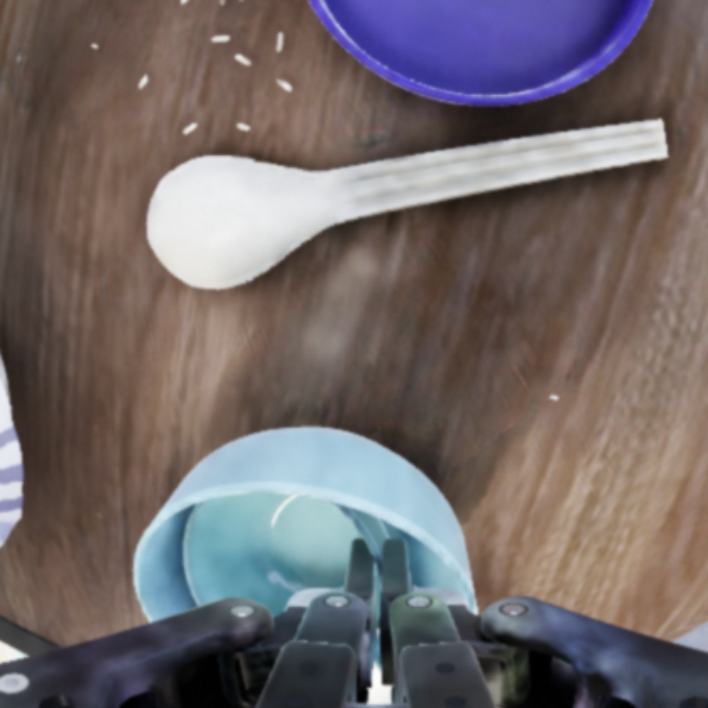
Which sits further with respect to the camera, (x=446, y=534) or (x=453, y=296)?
(x=453, y=296)

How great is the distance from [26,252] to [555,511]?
197 mm

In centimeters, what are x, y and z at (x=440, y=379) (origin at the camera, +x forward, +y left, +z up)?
(17.0, -2.5, -0.8)

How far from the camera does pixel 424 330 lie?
164mm

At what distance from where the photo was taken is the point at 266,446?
0.456ft

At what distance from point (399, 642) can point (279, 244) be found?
0.335 ft

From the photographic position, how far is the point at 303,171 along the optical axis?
0.15 meters

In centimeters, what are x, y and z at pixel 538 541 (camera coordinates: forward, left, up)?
(19.1, -6.4, -6.8)

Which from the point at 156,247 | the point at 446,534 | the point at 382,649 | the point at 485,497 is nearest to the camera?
the point at 382,649

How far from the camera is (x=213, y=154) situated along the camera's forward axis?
5.92 inches

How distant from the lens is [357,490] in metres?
0.12

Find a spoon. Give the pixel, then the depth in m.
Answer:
(212, 240), 0.146 m

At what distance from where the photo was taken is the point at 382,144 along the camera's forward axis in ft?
0.48

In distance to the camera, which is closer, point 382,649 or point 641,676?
point 641,676

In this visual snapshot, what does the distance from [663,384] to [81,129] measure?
0.20 metres

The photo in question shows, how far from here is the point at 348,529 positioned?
0.17 metres

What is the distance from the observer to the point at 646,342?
15.9 centimetres

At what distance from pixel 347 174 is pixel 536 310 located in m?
0.07
